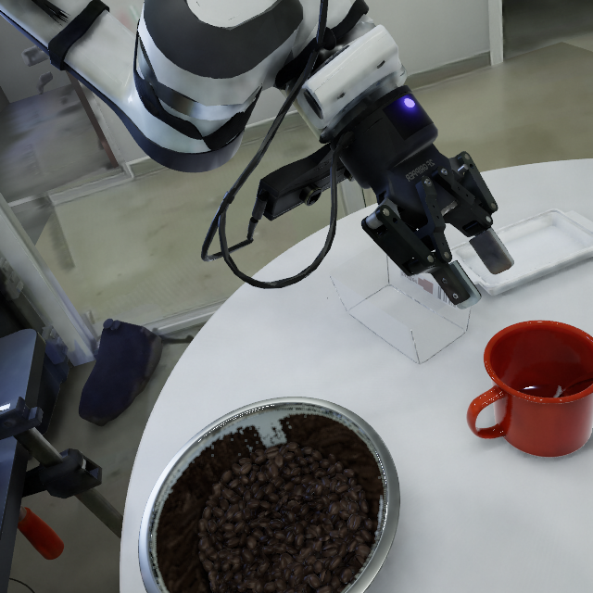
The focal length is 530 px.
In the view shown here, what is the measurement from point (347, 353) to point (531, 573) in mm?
285

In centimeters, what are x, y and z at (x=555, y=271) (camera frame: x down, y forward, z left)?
(-3.0, 63.0, -30.7)

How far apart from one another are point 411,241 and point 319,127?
0.11m

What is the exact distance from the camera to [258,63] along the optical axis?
1.206ft

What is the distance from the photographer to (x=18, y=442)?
48.7 centimetres

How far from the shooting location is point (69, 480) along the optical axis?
0.52 meters

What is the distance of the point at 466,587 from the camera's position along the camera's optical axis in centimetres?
38.8

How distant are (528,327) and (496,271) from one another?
5.8 cm

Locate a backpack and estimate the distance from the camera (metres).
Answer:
(122, 379), 1.667 metres

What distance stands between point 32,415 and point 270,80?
0.35 meters

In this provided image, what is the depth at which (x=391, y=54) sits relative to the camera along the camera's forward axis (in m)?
0.35

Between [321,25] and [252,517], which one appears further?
[252,517]

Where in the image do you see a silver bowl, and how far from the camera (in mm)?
(170, 520), 426 mm

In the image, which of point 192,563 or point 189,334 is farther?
point 189,334

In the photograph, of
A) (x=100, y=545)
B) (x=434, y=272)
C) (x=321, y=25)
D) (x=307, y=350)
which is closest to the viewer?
(x=321, y=25)

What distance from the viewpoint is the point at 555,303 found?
58.9 centimetres

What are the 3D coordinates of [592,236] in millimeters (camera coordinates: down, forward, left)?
(-71, 635, -353)

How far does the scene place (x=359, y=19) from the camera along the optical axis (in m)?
0.39

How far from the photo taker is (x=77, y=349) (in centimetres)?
193.4
